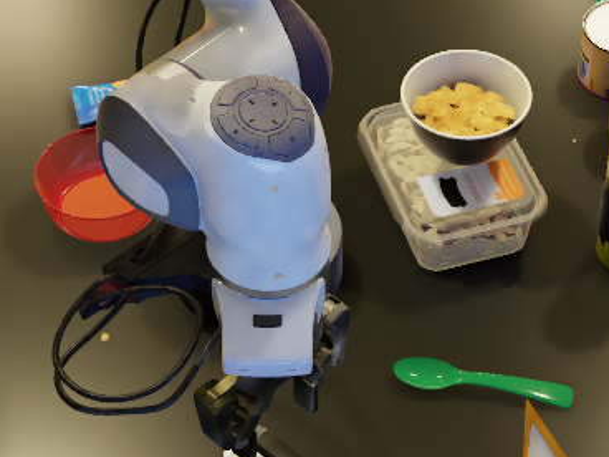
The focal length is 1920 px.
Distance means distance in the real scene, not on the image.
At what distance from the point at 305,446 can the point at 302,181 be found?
41.2 centimetres

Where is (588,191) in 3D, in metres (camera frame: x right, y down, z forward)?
(0.268, -0.035, 1.807)

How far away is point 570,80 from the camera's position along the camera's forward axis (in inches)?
75.34

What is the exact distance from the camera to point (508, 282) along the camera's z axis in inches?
68.09

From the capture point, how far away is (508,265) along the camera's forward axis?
174.3cm

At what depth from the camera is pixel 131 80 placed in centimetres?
132.9

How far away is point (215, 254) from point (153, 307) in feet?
1.315

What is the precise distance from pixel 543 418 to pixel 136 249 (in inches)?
16.36

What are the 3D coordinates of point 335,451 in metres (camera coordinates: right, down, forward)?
(0.026, 0.186, 1.603)

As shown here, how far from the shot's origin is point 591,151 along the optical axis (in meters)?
1.843

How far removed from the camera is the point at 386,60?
6.359 ft

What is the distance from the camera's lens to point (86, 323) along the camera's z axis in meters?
1.705

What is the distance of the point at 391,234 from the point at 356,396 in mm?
194

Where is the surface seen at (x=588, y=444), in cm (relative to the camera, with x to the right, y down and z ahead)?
(23.9, 18.2, 160.2)

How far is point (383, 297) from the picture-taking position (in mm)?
1720

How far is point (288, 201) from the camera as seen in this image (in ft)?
4.132
